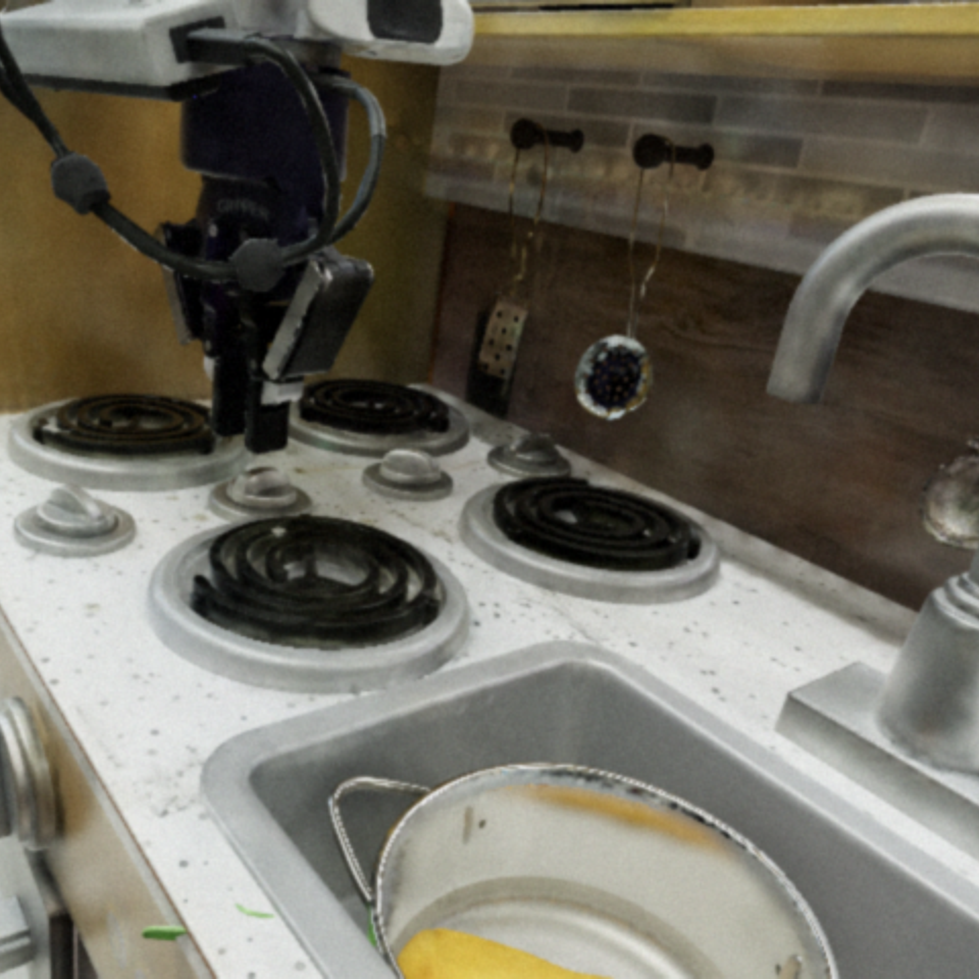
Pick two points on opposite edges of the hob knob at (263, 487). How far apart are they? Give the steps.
True span ≈ 3.5 cm
Endpoints: (228, 487), (293, 487)
Apparent span = 293 − 228 = 65 px
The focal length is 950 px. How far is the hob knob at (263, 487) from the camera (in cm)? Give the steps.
Depth = focal length × true span / apparent span = 950 × 3.5 / 65 = 51.2 cm
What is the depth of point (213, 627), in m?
0.352
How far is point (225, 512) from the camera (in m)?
0.471
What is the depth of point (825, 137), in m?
0.449
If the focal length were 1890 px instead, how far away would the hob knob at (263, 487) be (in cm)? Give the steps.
Depth = focal length × true span / apparent span = 1890 × 3.5 / 65 = 101.8 cm
